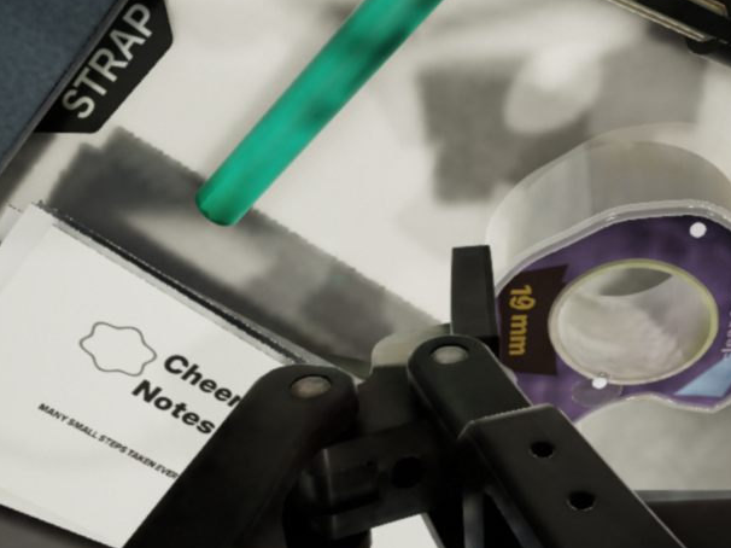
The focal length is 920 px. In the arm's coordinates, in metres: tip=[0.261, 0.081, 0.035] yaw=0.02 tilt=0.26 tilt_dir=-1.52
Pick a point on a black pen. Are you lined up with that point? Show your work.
Black pen: pixel (712, 18)
Going straight down, the gripper lands at: (587, 164)
Offset right in the image ~ 0.018 m
Offset up in the image ~ 0.042 m
Image right, in the arm's axes = (cos(yaw), sin(yaw)) = (cos(0.02), sin(0.02)) = (1.000, 0.020)
Image up, in the arm's axes = (-sin(yaw), cos(yaw)) = (-0.020, 1.000)
Move = offset right * image right + offset up * image up = 0.018 * (1.000, 0.020) + 0.042 * (-0.020, 1.000) = (0.017, 0.042) m
Target = tip + move = (0.261, 0.081) + (0.017, 0.042) = (0.278, 0.123) m
Distance to move = sqrt(0.017**2 + 0.042**2) = 0.045 m
Lined up (within 0.02 m)? 0.045 >= 0.02, so no
